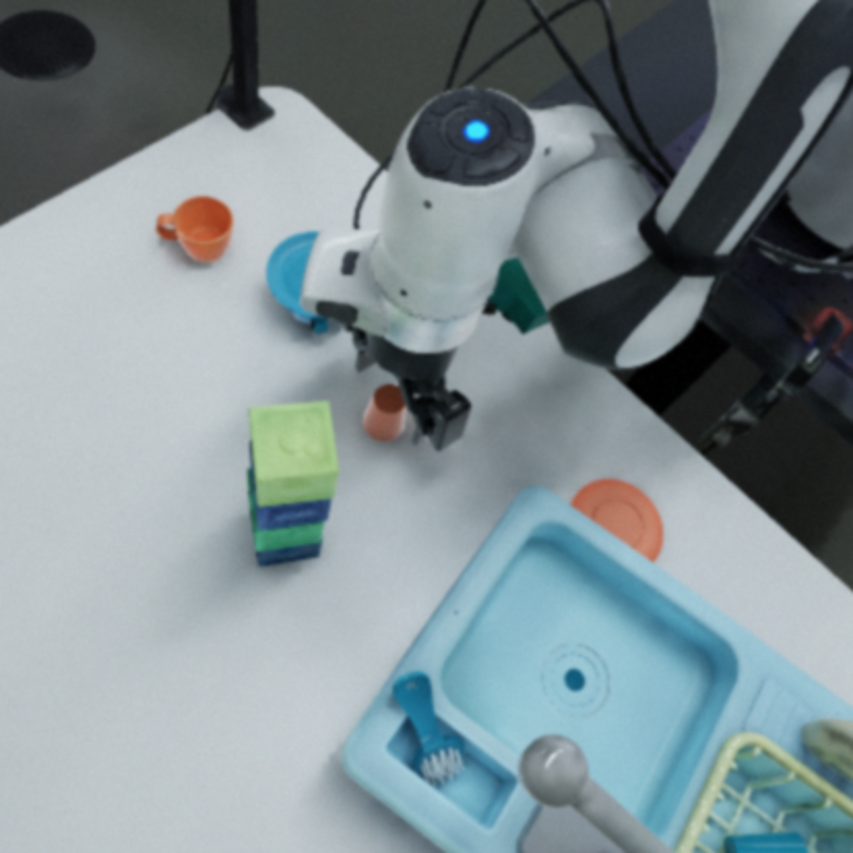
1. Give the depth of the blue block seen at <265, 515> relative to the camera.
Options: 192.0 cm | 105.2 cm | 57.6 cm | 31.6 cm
57.6 cm
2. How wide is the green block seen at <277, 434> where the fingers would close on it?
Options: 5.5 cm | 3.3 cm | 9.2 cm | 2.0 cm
5.5 cm
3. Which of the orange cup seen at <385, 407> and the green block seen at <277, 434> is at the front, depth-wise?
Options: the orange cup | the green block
the green block
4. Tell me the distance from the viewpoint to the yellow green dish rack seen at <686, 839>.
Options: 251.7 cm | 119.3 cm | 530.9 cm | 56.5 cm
56.5 cm
